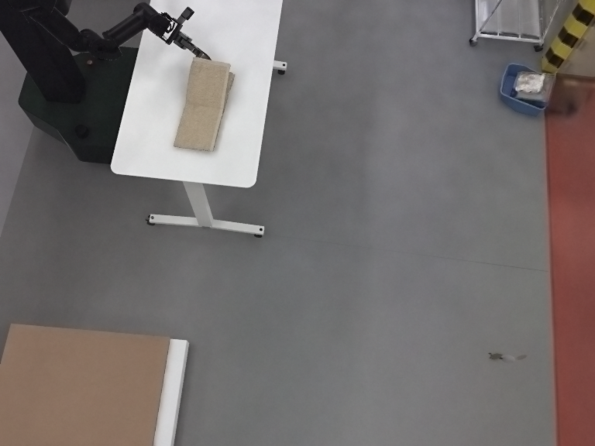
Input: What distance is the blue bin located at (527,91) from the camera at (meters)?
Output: 3.57
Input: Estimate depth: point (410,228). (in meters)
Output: 3.35
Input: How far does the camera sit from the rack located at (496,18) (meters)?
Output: 3.76
